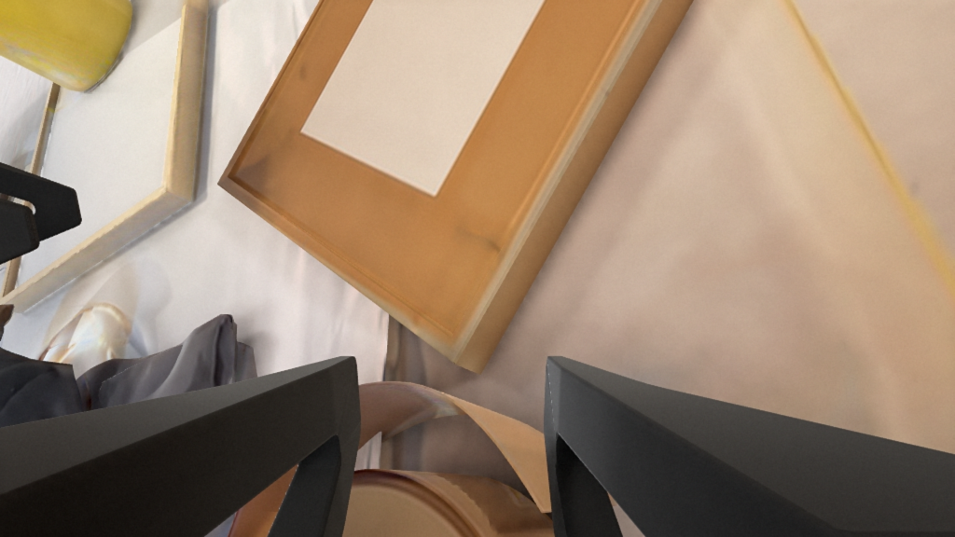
If I want the fingers aimed exactly at the spot at <174, 45>, how do I shift them without going forward? I need it in millimeters. Format: JSON Positive means right and up.
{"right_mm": -208, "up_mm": 65}
Up or down relative to the camera picture to get the arm pointing at the spot at <641, 89>? Format: JSON
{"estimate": "up"}
Need the left-right offset of the spot at <170, 133> wrt the fingertips. I need it in millimeters. Format: JSON Positive means right.
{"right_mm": -185}
The spot at <170, 133> - up or down from the gripper axis in the wrist image? Format: JSON
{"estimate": "up"}
Give the lateral move that would center the gripper on the spot at <641, 89>. I need it in millimeters. Format: JSON Use signs: + is right.
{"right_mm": 62}
